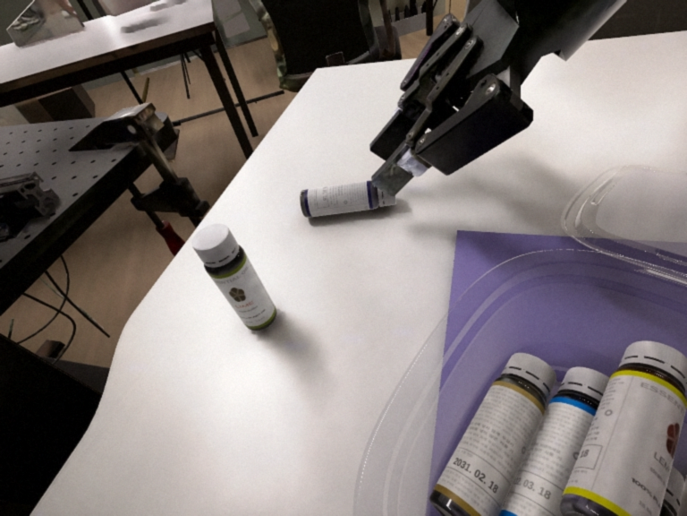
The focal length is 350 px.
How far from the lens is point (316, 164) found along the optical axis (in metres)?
0.365

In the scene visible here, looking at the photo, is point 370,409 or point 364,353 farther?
point 364,353

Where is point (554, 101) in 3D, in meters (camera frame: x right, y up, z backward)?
(0.216, 0.160, -0.363)

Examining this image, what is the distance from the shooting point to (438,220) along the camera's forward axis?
0.276 meters

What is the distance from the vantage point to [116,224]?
1.742 meters

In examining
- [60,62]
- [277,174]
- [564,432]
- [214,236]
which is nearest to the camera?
[564,432]

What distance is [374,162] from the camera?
348mm

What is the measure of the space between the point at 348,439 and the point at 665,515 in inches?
4.85

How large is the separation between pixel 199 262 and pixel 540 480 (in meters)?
0.265

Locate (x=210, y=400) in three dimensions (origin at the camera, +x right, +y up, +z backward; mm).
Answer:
(-79, -84, -209)

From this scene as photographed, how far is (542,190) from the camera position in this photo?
27.8 centimetres

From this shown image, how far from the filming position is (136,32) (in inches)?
46.82

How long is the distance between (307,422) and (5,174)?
1.579 feet

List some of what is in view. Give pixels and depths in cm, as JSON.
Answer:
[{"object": "white bottle", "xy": [335, 202], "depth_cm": 28.7}]

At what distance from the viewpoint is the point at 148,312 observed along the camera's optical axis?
26.7cm

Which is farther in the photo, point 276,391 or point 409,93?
point 409,93

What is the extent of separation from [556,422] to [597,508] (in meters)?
0.040

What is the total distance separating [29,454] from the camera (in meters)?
0.353
